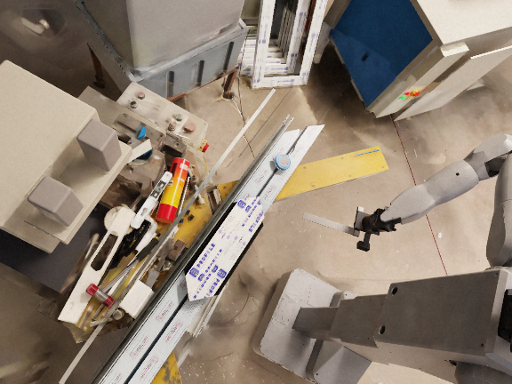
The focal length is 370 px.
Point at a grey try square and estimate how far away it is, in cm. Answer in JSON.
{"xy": [312, 218], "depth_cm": 146.4}
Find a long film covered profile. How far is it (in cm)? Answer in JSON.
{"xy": [150, 359], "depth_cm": 118.6}
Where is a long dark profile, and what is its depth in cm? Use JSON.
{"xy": [156, 297], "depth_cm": 124.9}
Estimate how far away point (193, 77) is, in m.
2.03
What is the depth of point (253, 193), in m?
1.45
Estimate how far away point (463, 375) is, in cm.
80.3
